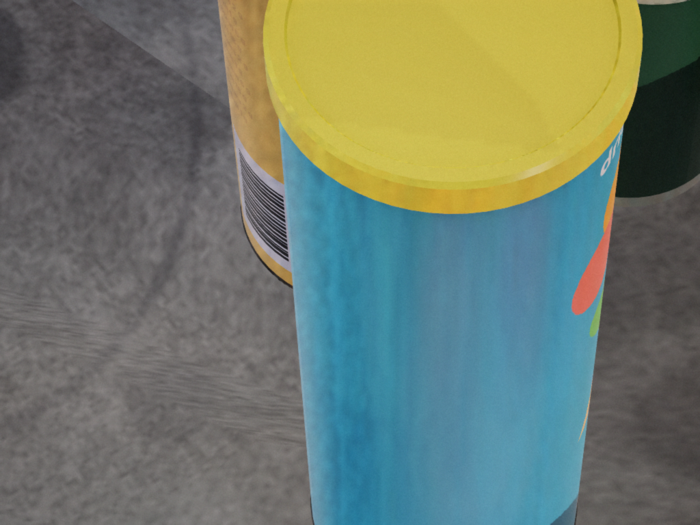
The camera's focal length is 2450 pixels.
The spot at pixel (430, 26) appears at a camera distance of forty-six centimetres.
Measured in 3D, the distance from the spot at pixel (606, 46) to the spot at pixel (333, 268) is seven centimetres.
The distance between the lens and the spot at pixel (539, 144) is forty-four centimetres.
